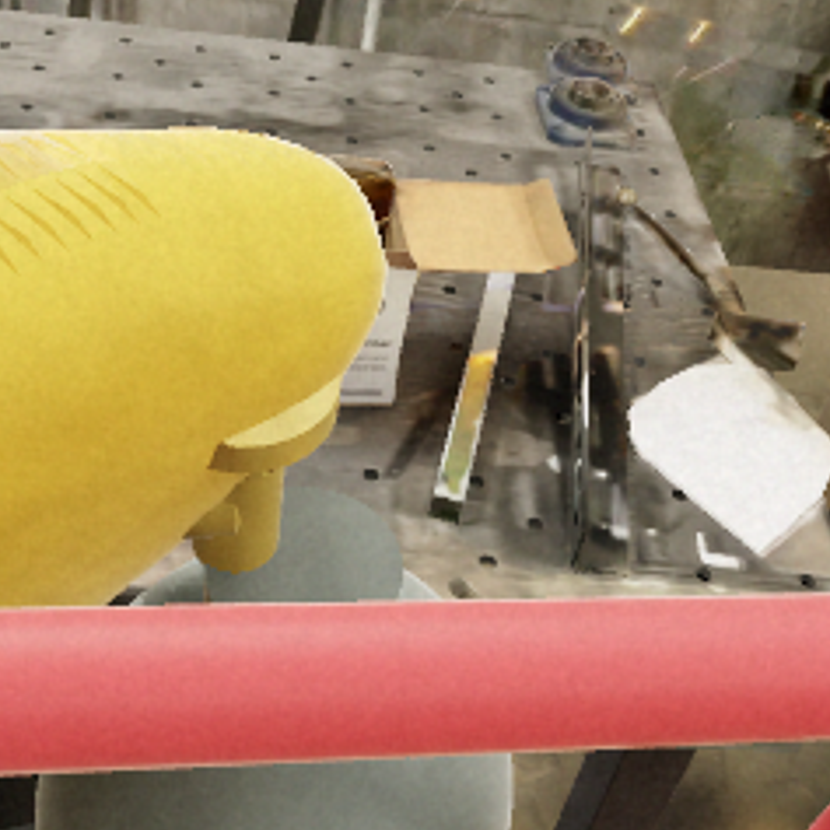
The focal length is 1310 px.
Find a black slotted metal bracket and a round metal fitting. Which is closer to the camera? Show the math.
Black slotted metal bracket: pixel (600, 544), depth ≈ 119.4 cm
Round metal fitting: pixel (565, 103), depth ≈ 173.4 cm
Compare the depths: 119.4 < 173.4
Answer: black slotted metal bracket
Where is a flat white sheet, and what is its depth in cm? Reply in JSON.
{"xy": [737, 453], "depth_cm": 131.4}
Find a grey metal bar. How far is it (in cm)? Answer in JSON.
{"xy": [478, 372], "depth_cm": 130.9}
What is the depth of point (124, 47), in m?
1.75
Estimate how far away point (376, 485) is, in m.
1.21
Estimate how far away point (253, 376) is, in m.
0.36
